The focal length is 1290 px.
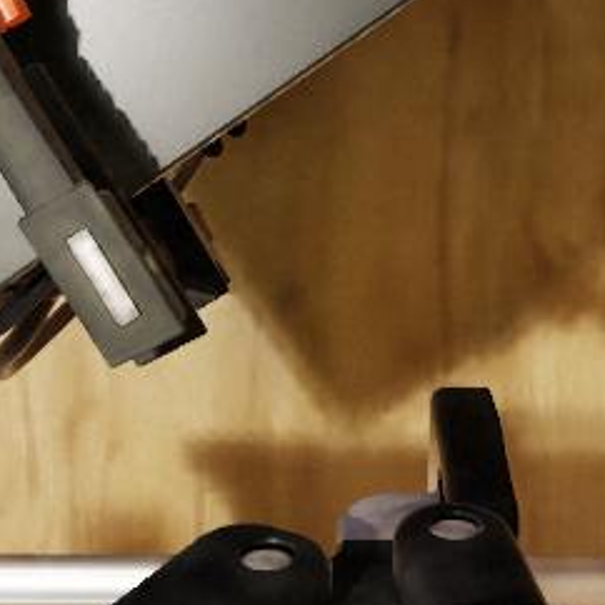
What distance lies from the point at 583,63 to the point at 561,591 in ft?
2.589

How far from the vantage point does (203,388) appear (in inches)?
40.95

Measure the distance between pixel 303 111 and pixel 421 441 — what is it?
276 mm

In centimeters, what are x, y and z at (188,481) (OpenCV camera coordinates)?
(-9.3, 14.6, 105.2)

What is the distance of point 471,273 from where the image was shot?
101.7 cm

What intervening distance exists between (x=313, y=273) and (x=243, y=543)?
0.903 meters

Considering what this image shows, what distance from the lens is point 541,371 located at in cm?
102.6

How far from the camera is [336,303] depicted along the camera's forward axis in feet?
3.363

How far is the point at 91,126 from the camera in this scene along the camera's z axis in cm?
28.1

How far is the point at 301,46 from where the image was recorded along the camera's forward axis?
276 millimetres

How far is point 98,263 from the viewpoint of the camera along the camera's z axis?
24.0 cm

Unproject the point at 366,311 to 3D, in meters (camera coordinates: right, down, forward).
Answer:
(0.051, 0.007, 1.025)

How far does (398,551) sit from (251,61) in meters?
0.173

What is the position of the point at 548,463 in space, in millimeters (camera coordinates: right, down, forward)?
(201, 131, 1037)

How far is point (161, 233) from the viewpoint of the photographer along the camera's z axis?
330 mm

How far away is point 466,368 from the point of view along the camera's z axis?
1028mm
